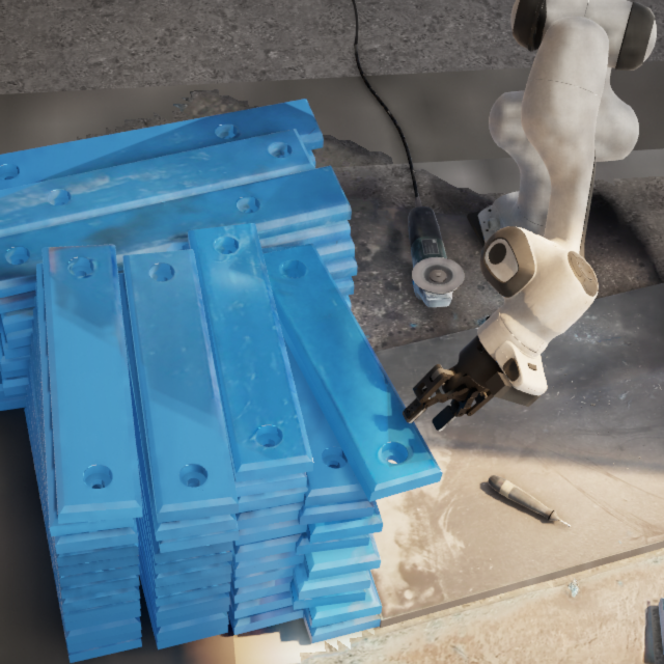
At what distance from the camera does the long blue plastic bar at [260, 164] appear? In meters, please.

2.51

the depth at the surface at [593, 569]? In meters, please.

2.38

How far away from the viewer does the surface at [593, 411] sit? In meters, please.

2.56

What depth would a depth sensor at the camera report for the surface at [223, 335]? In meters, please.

2.22

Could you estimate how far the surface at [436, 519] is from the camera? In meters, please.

2.40

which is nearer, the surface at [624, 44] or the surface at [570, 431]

surface at [624, 44]

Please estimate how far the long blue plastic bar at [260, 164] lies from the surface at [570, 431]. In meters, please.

0.70

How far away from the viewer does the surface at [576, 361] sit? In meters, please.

2.63

